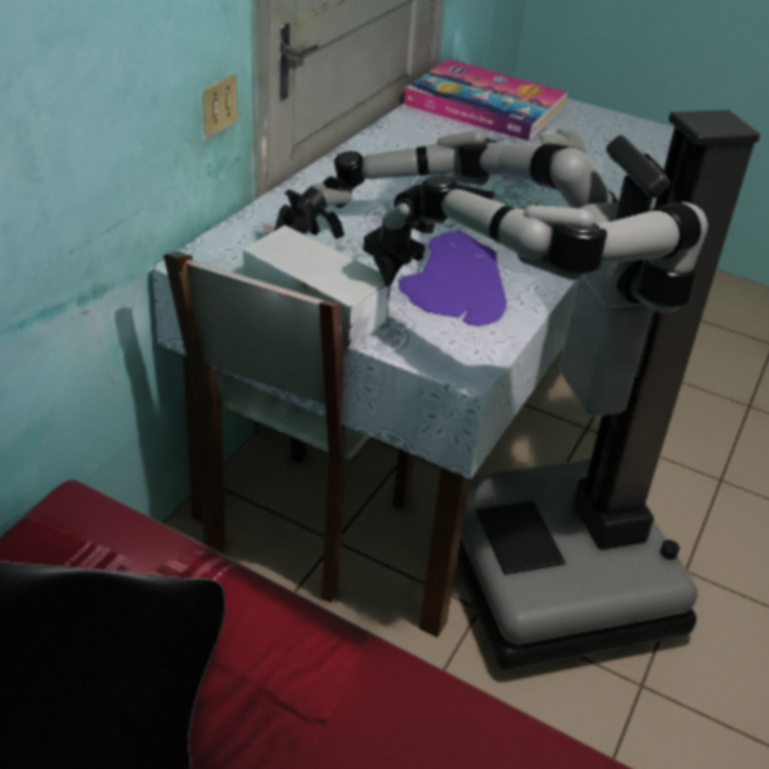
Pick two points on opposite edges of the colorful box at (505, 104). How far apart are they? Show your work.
Actual size ~ 41.2 cm
Endpoints: (417, 79), (553, 118)
Apparent size = sqrt((553 - 417)**2 + (118 - 79)**2) = 141 px
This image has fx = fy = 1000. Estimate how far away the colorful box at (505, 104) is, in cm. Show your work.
Depth = focal length * actual size / apparent size = 1000 * 41.2 / 141 = 292.2 cm
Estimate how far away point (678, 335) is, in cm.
202.4
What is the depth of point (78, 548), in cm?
195.0
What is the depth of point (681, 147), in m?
1.825
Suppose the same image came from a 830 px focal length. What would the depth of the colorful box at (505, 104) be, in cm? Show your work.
Depth = focal length * actual size / apparent size = 830 * 41.2 / 141 = 242.5 cm
